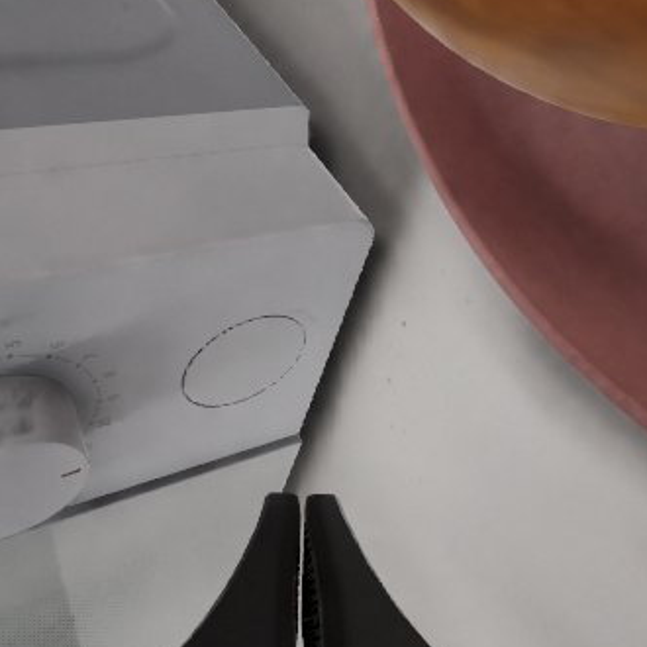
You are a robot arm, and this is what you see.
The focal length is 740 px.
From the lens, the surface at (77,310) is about 15.7 centimetres away.
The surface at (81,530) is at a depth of 22.4 centimetres.
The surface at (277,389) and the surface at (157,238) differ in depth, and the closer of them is the surface at (157,238).
